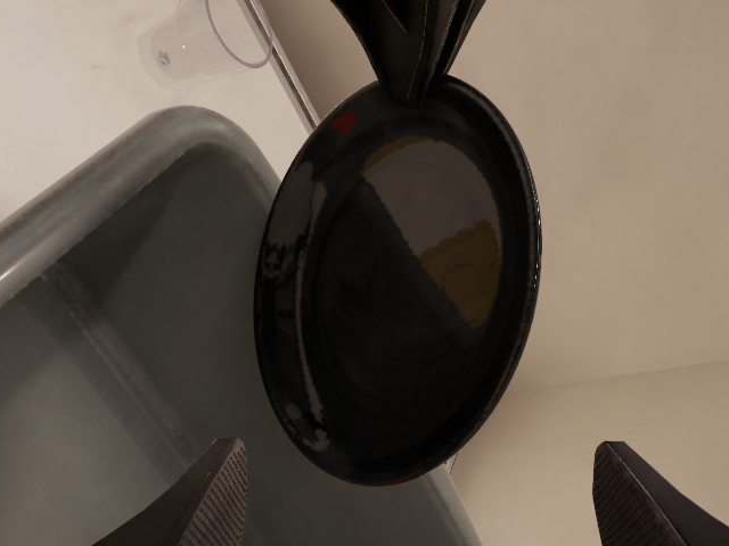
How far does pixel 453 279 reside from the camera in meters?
0.29

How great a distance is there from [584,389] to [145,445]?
19.54 inches

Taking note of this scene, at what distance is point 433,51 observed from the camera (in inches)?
10.70

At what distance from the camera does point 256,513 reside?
53.0cm

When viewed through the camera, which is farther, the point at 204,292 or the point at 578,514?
the point at 578,514

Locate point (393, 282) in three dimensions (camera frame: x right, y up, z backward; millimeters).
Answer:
(11, -4, -311)

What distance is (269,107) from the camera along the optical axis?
2.217 ft

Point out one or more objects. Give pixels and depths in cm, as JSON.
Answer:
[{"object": "clear cup", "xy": [239, 32], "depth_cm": 57.7}, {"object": "black plate", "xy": [447, 298], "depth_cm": 29.0}]

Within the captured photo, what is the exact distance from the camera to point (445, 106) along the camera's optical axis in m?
0.29

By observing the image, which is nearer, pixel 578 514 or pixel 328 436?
pixel 328 436

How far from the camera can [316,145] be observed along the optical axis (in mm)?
343

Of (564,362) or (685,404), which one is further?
(564,362)

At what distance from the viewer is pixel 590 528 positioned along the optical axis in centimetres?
67.0

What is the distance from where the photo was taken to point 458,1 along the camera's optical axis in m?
0.26

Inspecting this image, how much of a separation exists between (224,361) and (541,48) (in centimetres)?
38.8

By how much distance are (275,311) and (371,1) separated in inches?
5.45

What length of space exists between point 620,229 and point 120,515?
1.619ft

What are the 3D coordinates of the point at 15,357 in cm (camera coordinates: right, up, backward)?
(-18.3, -4.4, -43.2)
